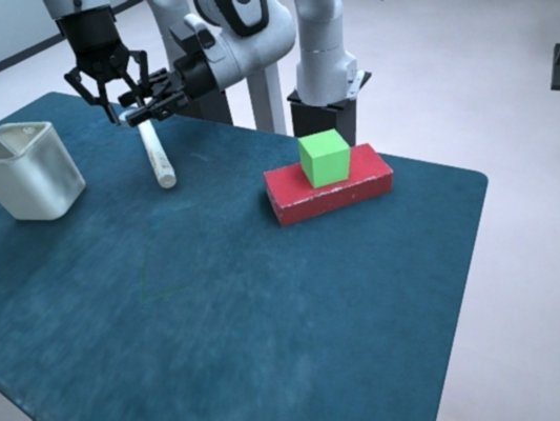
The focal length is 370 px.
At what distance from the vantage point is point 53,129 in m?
0.762

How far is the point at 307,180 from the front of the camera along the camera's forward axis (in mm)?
707

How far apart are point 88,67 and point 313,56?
0.530 meters

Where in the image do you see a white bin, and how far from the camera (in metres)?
(33, 168), 0.714 metres

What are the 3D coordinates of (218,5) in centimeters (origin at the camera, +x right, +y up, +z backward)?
(-10.0, 33.1, -59.4)

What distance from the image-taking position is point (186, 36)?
1.904 feet

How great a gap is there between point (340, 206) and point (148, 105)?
1.277 feet

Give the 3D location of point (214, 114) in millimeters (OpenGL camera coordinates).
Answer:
(-232, 344, -1312)

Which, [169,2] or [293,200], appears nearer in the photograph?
[293,200]

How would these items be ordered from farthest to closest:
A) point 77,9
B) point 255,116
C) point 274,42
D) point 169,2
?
point 255,116
point 169,2
point 274,42
point 77,9

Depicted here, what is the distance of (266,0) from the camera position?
24.23 inches

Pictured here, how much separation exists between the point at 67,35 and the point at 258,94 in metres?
0.727

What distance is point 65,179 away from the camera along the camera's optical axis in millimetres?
799

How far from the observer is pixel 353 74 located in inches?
40.64

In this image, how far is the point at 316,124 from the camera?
1.029 m

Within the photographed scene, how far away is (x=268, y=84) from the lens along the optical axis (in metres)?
1.181

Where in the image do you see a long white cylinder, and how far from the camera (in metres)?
(163, 171), 0.809 metres

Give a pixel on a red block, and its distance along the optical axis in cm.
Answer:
(364, 167), 71.3 cm

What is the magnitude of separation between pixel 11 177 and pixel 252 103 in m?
0.762

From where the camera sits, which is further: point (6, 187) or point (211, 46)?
point (6, 187)

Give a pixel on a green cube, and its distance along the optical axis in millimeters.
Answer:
(320, 147), 658 millimeters
